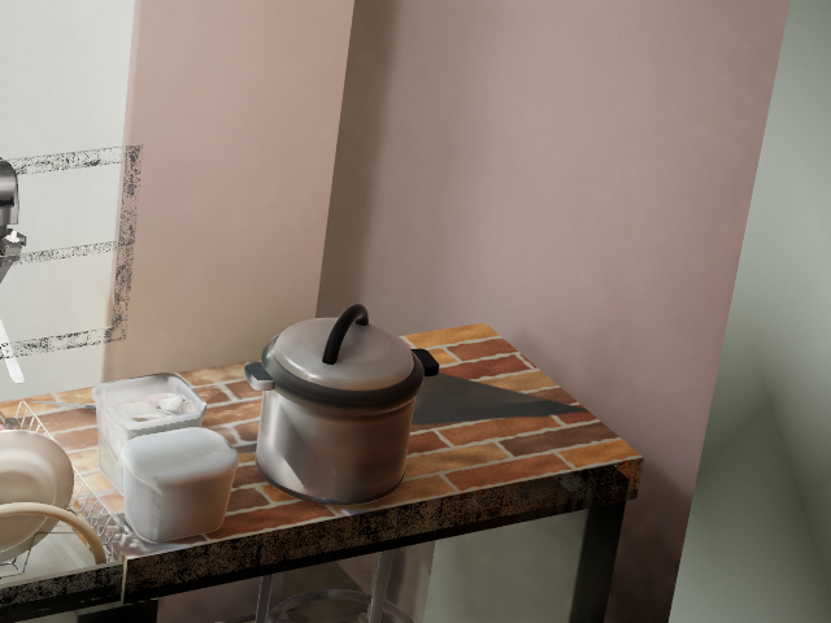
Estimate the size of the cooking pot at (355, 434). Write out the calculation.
Physical size ≈ 32.4 cm
Opposite edges: (298, 499), (362, 305)
Size in pixels = √((362 − 298)² + (499 − 305)²) = 204 px
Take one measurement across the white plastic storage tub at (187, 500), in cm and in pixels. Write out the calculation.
Physical size ≈ 15.7 cm
Opposite edges: (124, 500), (226, 507)
Size in pixels = √((226 − 124)² + (507 − 500)²) = 102 px
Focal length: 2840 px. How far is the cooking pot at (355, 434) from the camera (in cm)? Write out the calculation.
Distance = focal length × physical size / size in pixels = 2840 × 32.4 / 204 = 451.1 cm
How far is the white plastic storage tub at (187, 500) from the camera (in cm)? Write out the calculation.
Distance = focal length × physical size / size in pixels = 2840 × 15.7 / 102 = 437.1 cm
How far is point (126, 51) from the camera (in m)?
5.029
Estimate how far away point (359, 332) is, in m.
4.512
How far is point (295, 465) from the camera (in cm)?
447.1
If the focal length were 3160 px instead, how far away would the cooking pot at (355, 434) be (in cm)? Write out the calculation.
Distance = focal length × physical size / size in pixels = 3160 × 32.4 / 204 = 501.9 cm
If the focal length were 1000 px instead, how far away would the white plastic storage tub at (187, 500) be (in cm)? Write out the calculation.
Distance = focal length × physical size / size in pixels = 1000 × 15.7 / 102 = 153.9 cm
